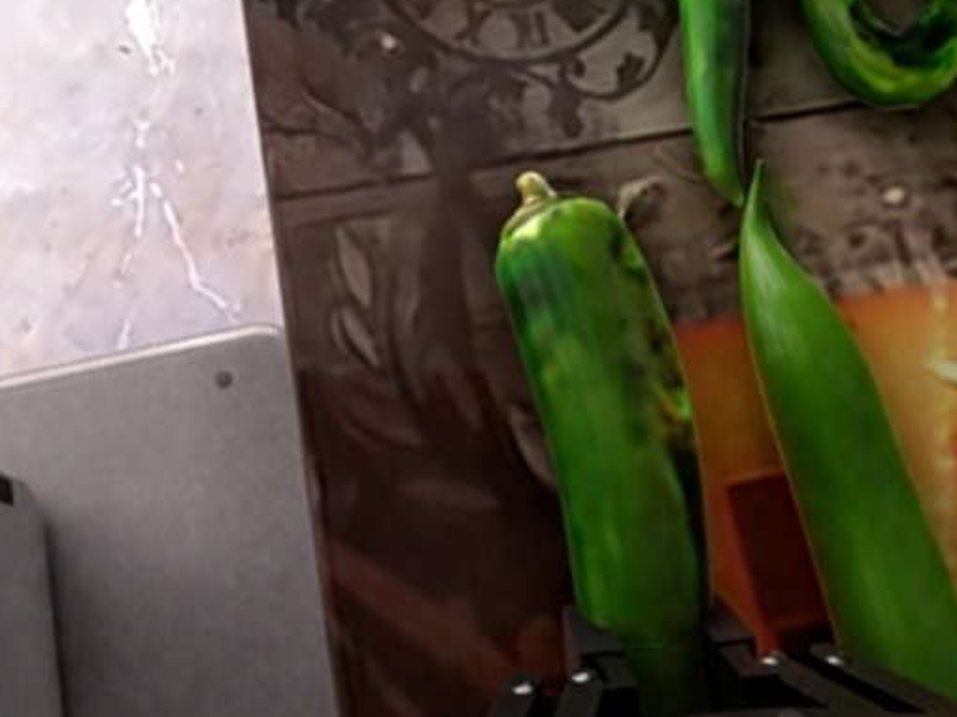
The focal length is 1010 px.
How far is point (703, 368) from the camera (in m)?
0.23
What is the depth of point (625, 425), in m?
0.19
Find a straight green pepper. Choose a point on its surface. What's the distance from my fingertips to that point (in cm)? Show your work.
Where the fingertips would meet: pixel (644, 645), depth ≈ 19.3 cm
Straight green pepper: pixel (561, 325), depth ≈ 19.7 cm
Forward = object depth - fingertip depth = 19.7 - 19.3 = 0.4 cm
Right of the fingertips ≈ -1.5 cm
Down from the fingertips ≈ -6.1 cm
Total distance = sqrt(forward^2 + right^2 + down^2) = sqrt(0.4^2 + (-1.5)^2 + (-6.1)^2) = 6.3 cm
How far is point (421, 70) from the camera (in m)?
0.25
